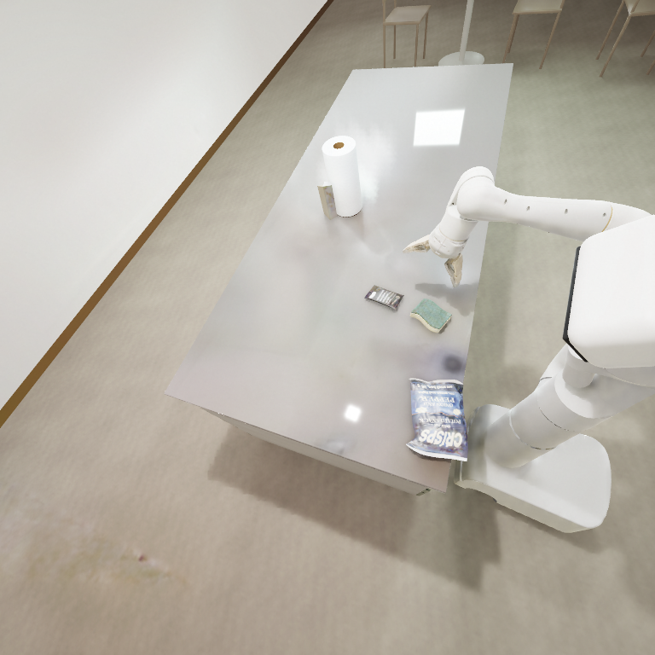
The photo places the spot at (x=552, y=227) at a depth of 694mm.
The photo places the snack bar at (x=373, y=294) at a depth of 1107mm.
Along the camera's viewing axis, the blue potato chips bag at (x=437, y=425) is 836mm out.
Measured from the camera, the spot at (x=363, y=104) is 1771mm away.
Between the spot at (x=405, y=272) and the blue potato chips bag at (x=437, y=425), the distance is 556mm.
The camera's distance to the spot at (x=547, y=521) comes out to 1302mm.
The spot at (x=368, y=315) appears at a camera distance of 1085mm.
